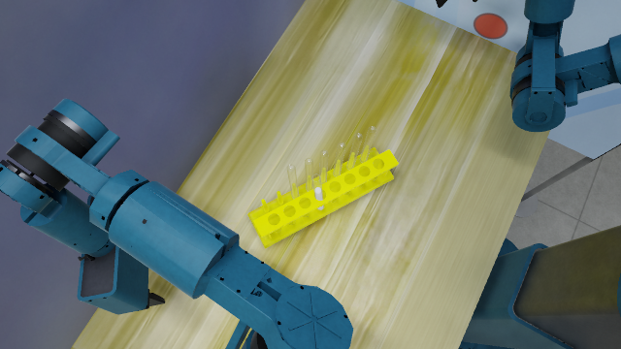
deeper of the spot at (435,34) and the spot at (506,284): The spot at (435,34).
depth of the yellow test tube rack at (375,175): 0.79 m.
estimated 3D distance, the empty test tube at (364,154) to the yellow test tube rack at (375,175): 0.06 m.
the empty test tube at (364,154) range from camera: 0.83 m.
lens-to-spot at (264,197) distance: 0.87 m.
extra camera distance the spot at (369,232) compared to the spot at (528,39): 0.15 m.
